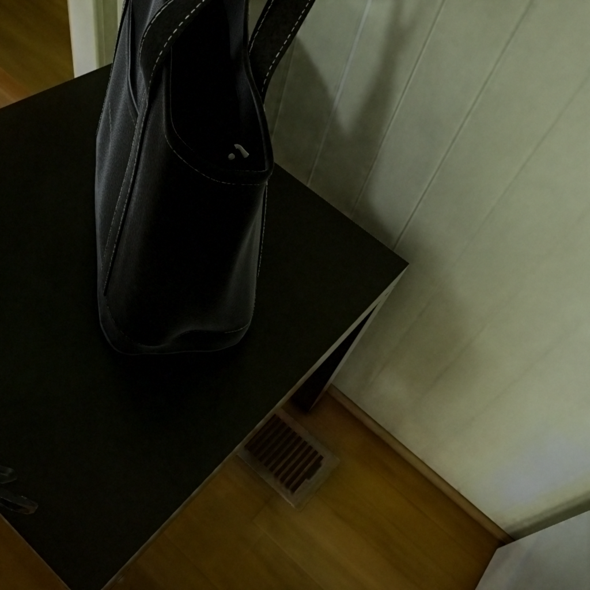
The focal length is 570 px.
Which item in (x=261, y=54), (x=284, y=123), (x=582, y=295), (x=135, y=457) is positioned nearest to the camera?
(x=261, y=54)

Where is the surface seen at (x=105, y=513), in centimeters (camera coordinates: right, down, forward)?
(-17.3, 20.0, 52.4)

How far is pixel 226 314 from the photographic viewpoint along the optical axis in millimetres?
543

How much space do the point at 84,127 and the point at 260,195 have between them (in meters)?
0.515

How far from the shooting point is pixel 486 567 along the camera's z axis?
102.7 centimetres

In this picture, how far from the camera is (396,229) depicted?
0.815m

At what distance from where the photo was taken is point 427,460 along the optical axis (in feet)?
3.572

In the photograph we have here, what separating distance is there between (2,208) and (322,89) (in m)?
0.430

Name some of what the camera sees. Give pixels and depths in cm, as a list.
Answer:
- black bag (152,257): 44.7 cm

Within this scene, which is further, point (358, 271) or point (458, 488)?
point (458, 488)

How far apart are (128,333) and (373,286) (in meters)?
0.333

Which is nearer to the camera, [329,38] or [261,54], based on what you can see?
[261,54]

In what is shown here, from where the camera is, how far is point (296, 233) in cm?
77.6

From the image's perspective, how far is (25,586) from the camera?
2.789 feet

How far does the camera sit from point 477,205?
709mm

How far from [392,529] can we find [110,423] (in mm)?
650

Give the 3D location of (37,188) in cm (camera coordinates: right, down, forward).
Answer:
(-32.3, -13.4, 71.8)

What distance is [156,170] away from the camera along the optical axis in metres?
0.393
